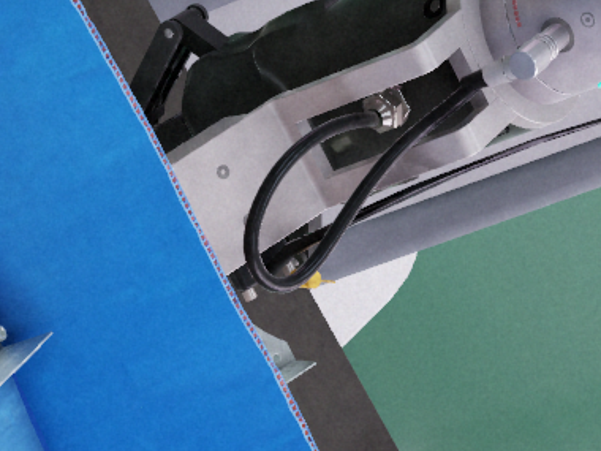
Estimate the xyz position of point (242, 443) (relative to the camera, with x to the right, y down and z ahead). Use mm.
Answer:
(-19, 73, 1191)

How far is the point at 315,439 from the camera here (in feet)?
5.457

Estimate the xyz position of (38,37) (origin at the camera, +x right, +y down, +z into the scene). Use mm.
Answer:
(-85, -61, 1152)

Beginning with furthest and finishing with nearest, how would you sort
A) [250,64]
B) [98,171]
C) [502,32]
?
1. [250,64]
2. [502,32]
3. [98,171]

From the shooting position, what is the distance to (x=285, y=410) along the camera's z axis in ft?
3.889

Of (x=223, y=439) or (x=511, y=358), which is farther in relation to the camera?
(x=511, y=358)

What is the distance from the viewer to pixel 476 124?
49.63 inches

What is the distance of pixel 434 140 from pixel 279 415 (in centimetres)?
13.3

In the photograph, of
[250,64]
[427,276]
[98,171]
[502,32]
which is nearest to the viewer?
[98,171]

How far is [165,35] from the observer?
1373mm

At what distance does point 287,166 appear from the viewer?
1.230 m

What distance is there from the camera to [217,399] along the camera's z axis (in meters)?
1.188

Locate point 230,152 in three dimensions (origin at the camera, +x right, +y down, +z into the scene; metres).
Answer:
(-0.026, -0.026, 1.284)

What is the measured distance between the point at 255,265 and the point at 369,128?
109 millimetres

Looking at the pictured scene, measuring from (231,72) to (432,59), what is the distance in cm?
13.3

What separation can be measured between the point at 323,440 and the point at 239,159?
0.404 m

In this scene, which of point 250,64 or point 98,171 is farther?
point 250,64

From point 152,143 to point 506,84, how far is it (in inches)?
6.85

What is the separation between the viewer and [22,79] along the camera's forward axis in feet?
3.807

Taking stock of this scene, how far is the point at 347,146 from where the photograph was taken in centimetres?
132.0

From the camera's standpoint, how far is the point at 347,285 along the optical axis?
8.033ft
